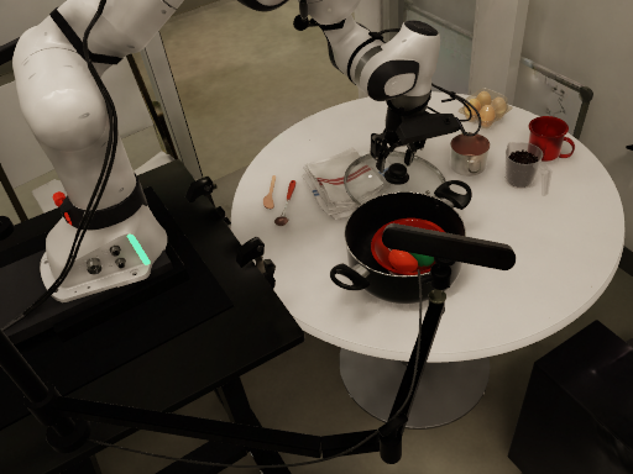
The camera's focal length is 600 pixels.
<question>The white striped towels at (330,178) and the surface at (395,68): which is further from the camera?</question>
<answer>That's the white striped towels at (330,178).</answer>
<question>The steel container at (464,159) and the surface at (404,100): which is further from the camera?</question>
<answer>That's the steel container at (464,159).</answer>
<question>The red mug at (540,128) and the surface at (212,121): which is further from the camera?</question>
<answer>That's the surface at (212,121).</answer>
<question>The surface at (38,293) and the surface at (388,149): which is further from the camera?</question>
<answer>That's the surface at (388,149).</answer>
